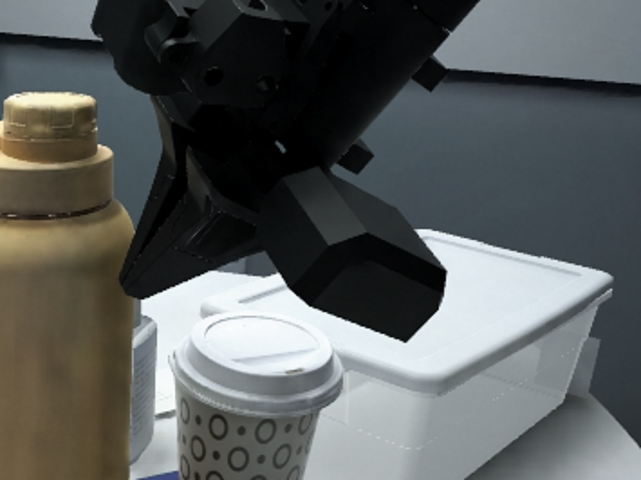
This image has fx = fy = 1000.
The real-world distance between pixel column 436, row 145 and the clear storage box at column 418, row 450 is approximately 151 cm.
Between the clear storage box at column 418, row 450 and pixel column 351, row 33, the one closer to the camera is pixel column 351, row 33.
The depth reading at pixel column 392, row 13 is 33 cm.
